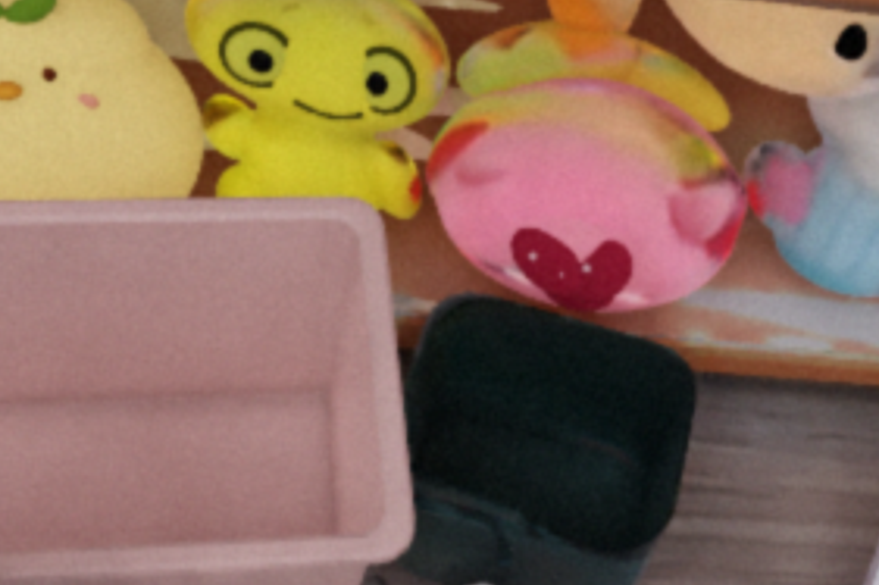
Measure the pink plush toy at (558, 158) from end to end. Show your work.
True span ≈ 18.6 cm
Endpoints: (447, 124), (744, 216)
Apparent span = √((744 - 447)² + (216 - 124)²) = 311 px
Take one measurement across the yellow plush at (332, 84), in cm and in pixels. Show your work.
True span ≈ 13.5 cm
Endpoints: (209, 70), (440, 98)
Apparent span = √((440 - 209)² + (98 - 70)²) = 233 px
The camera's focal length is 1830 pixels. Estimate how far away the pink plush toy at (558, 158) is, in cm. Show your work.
Depth = focal length · true span / apparent span = 1830 · 18.6 / 311 = 109.4 cm
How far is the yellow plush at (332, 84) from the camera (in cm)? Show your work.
Depth = focal length · true span / apparent span = 1830 · 13.5 / 233 = 106.0 cm
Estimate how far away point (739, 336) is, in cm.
116.3
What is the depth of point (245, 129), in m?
1.090
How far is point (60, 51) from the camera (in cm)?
100.5
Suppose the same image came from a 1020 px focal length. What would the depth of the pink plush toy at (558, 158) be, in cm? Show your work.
Depth = focal length · true span / apparent span = 1020 · 18.6 / 311 = 61.0 cm
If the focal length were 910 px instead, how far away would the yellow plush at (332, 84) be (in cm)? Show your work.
Depth = focal length · true span / apparent span = 910 · 13.5 / 233 = 52.7 cm
